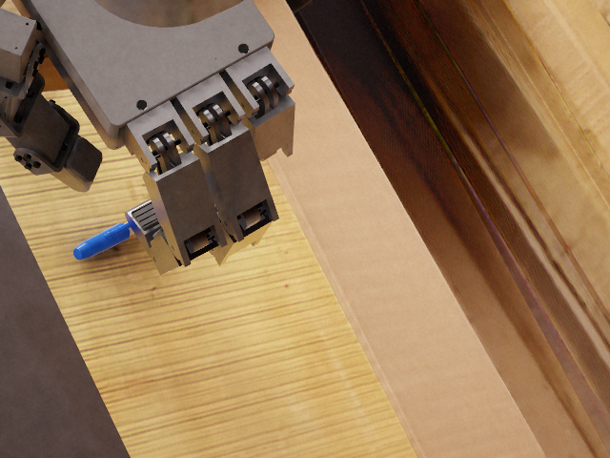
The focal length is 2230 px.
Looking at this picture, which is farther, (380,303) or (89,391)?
(380,303)

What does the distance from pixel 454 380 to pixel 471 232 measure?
0.505 m

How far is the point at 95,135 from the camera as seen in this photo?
4.077ft

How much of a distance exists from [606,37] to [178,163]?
3.473ft

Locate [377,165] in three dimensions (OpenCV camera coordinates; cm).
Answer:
(6.0, -5.2, 183.3)

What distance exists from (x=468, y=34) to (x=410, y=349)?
521mm

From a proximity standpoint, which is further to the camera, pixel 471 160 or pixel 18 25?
pixel 471 160

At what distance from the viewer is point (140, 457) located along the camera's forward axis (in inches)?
44.86

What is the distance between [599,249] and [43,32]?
3.513ft

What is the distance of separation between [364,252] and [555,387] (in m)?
0.468

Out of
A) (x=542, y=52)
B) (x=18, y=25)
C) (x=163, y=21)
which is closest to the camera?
(x=163, y=21)

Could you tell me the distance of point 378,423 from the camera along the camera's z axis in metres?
1.230

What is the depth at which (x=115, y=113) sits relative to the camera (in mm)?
1073

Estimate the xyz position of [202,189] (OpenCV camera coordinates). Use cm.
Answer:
(-5.0, -1.9, 109.2)

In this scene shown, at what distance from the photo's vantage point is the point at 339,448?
1207mm

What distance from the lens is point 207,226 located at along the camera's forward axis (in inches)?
43.45

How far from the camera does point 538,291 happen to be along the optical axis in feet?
7.145

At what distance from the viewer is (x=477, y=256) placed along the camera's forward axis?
86.78 inches

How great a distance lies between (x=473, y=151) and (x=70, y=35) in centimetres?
115.6

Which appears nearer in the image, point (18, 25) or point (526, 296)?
point (18, 25)

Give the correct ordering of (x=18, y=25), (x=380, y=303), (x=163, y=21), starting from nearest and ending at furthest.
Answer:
(x=163, y=21) → (x=18, y=25) → (x=380, y=303)

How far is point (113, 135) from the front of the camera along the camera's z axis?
1.084 m

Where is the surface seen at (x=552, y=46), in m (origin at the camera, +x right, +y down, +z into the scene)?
(0.234, -0.173, 2.113)
